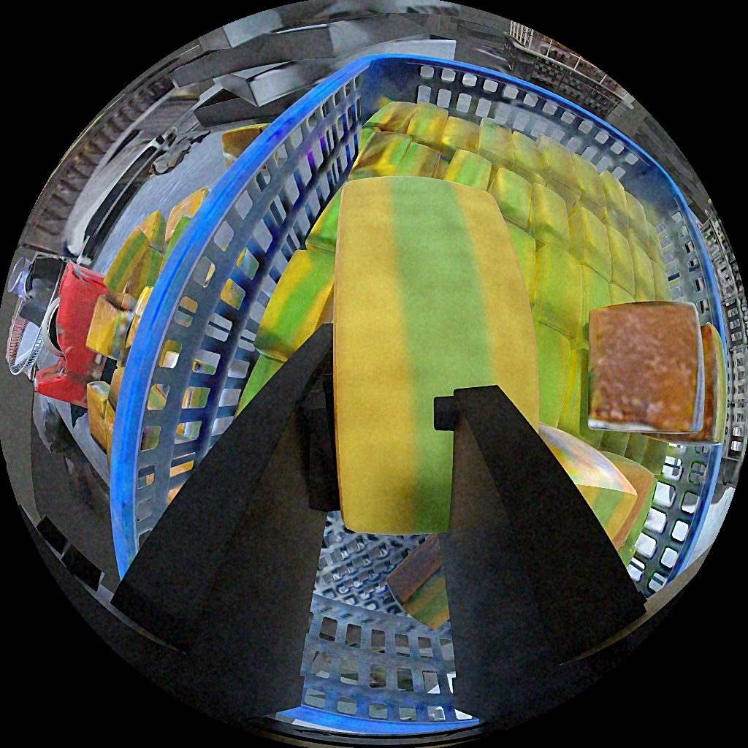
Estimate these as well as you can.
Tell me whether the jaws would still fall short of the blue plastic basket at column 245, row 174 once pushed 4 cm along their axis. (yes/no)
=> yes
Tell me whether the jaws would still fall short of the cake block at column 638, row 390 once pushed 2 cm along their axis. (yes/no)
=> no
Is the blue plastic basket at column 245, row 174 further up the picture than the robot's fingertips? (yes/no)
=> yes
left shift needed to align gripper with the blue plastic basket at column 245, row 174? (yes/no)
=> yes
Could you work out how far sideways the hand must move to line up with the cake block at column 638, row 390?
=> 14.6 cm right
